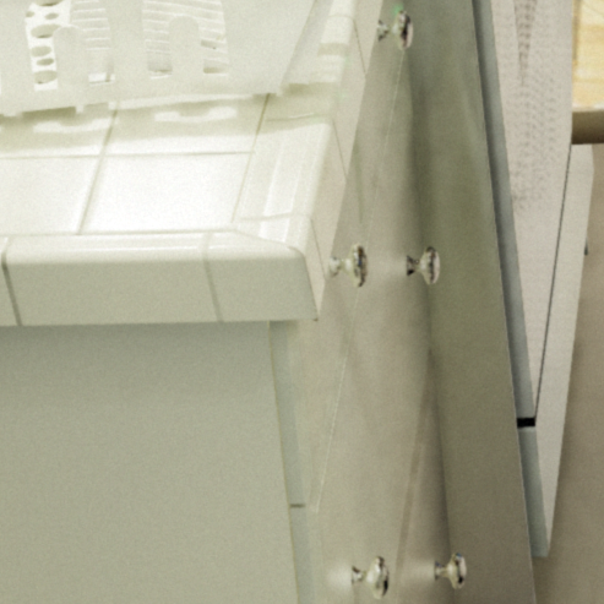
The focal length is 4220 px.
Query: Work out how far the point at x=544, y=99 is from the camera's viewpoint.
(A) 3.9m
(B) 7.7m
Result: (A) 3.9m
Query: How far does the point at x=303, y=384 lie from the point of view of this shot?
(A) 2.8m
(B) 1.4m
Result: (A) 2.8m
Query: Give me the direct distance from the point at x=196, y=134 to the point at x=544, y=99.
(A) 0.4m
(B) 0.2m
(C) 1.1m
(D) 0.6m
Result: (C) 1.1m
